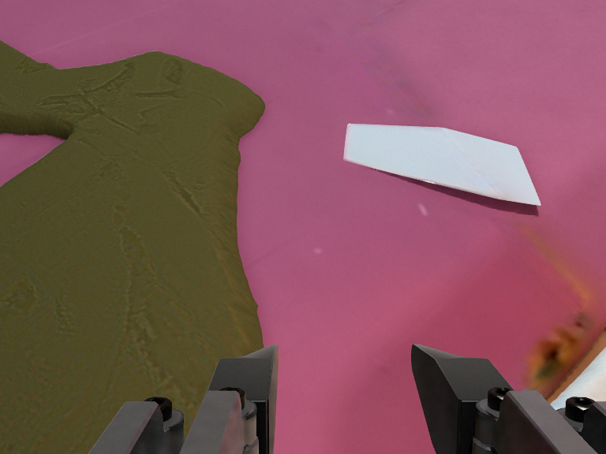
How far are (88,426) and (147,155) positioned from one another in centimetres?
16.8

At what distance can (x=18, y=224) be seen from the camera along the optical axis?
1.200ft

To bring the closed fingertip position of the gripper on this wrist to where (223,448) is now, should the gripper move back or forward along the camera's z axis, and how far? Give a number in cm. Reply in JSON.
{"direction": "back", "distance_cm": 9.5}

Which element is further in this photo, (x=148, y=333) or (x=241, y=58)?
(x=241, y=58)

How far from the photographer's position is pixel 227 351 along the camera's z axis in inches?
12.30

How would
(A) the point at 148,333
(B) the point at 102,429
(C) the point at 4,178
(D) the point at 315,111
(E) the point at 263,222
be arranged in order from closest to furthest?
(B) the point at 102,429 → (A) the point at 148,333 → (E) the point at 263,222 → (C) the point at 4,178 → (D) the point at 315,111

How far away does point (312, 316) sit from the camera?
339 mm

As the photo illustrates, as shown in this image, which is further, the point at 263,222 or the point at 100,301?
the point at 263,222

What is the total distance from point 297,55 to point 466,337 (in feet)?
0.816

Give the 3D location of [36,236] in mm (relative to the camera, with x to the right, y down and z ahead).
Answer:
(-140, 5, 360)

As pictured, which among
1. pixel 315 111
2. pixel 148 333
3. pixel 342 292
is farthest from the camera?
pixel 315 111

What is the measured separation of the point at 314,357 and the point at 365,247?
2.86 inches

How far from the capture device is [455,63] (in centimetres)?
47.7

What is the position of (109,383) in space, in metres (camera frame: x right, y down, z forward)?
(-0.085, 0.069, 0.302)

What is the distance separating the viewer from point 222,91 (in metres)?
0.440

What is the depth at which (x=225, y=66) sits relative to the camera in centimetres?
47.9

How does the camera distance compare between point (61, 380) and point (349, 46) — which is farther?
point (349, 46)

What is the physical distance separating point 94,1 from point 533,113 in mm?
342

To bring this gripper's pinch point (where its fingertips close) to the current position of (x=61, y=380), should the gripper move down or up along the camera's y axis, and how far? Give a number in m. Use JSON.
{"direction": "down", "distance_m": 0.034}

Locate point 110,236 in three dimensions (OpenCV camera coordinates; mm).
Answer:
(-101, 5, 360)

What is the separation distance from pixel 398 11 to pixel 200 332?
0.318m

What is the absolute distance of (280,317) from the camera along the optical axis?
13.36 inches

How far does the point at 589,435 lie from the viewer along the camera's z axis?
11.1cm

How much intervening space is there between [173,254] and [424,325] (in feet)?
0.429

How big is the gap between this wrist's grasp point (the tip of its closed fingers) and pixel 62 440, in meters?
0.155

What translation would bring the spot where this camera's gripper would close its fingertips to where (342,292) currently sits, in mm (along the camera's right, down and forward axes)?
(8, -1, 158)

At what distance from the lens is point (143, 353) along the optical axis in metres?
0.312
